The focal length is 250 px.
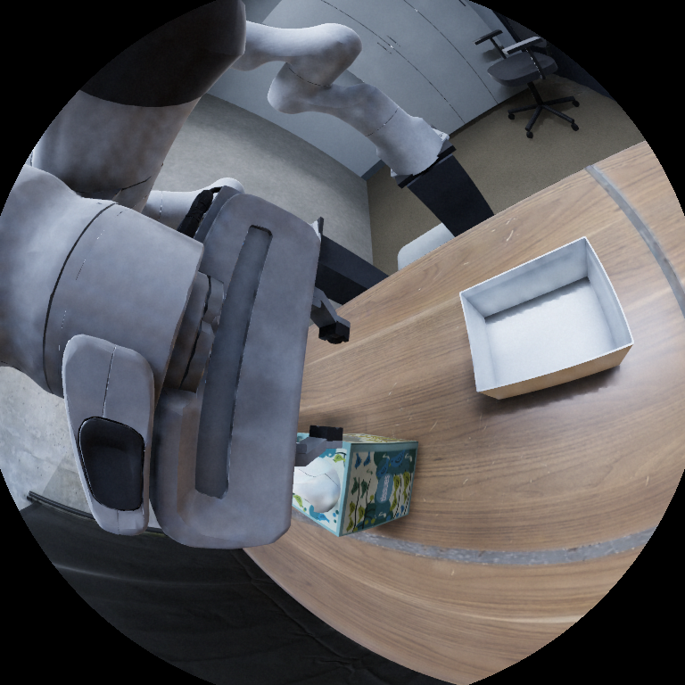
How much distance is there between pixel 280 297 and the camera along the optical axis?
133 mm

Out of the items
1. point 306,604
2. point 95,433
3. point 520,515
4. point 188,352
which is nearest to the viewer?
point 95,433

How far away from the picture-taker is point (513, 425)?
22.9 centimetres

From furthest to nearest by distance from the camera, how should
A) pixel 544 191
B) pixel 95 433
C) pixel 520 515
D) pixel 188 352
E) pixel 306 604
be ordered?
pixel 306 604 → pixel 544 191 → pixel 520 515 → pixel 188 352 → pixel 95 433

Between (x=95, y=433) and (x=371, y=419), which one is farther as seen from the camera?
(x=371, y=419)

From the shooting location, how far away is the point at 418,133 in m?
0.395

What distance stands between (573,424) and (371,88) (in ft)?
2.076

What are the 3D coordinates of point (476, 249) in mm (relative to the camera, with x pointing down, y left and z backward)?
(-142, -204, -327)

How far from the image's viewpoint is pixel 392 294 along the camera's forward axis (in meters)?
0.451

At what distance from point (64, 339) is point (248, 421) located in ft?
0.276

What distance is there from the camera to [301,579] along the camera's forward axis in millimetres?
394

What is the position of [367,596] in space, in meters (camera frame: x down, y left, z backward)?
(0.428, -0.043, -0.268)

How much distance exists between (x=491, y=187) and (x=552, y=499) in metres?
1.779

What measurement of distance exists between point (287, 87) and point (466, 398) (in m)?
0.629

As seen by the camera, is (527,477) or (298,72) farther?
(298,72)

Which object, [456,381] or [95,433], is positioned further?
[456,381]

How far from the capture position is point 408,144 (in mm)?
413

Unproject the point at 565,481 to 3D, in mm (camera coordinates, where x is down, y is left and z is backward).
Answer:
(143, -230, -157)

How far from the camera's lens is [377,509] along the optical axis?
25.3 cm

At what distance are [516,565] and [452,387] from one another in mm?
252

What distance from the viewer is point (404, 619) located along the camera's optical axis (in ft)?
0.670

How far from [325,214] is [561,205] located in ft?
6.185

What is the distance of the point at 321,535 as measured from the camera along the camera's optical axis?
0.400m
